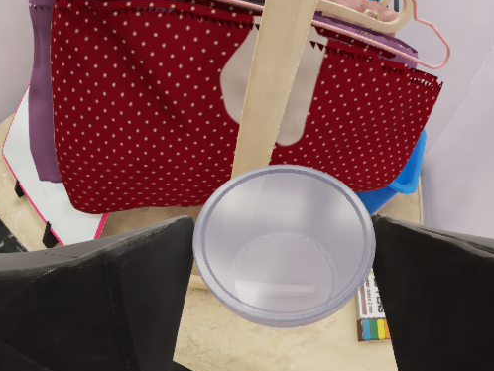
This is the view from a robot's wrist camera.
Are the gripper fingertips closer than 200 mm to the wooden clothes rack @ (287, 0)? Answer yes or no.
Yes
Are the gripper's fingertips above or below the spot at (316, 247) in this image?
Above
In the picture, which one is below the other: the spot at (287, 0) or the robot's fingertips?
The robot's fingertips
